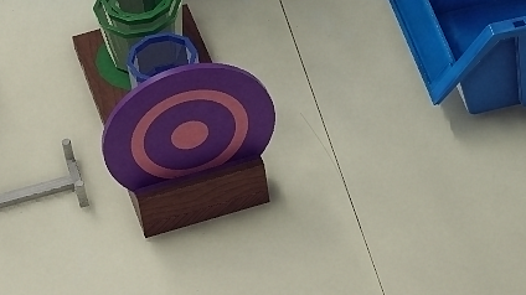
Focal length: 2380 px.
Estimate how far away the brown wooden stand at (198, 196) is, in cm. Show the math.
Physical size ≈ 8.6 cm
Endpoints: (136, 214), (266, 178)
Size in the image = √((266 − 136)² + (214 − 178)²) = 135 px
Depth = focal length × physical size ÷ size in the image = 2380 × 8.6 ÷ 135 = 151.6 cm
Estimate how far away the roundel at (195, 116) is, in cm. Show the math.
Physical size ≈ 11.0 cm
Endpoints: (102, 144), (270, 95)
Size in the image = √((270 − 102)² + (144 − 95)²) = 175 px
Depth = focal length × physical size ÷ size in the image = 2380 × 11.0 ÷ 175 = 149.6 cm
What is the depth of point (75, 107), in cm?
162.5
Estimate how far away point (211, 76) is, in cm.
146.3
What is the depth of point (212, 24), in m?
1.663
